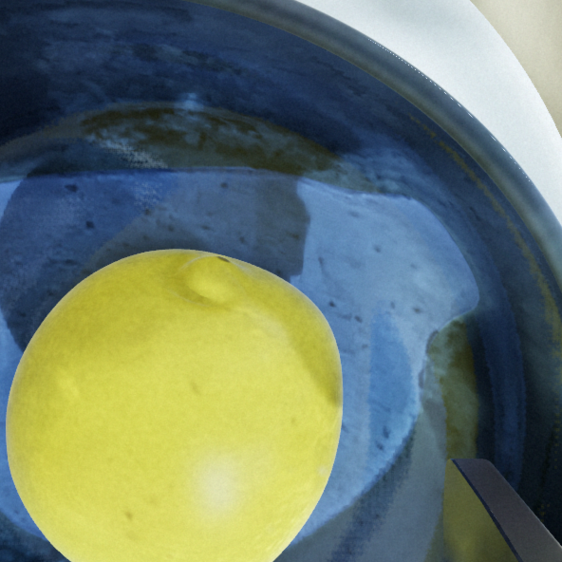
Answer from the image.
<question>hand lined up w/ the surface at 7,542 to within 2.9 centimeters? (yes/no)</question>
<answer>No.</answer>
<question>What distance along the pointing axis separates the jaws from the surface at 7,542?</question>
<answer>Moving straight along its axis, the tool tip reaches the level of the surface at 7,542 after 4.2 centimeters.</answer>
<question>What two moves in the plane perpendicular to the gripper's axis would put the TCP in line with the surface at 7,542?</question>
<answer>In the end effector's frame, pointing the fingers straight at the surface at 7,542 calls for a shift of 5.9 centimeters left and 3.4 centimeters down.</answer>
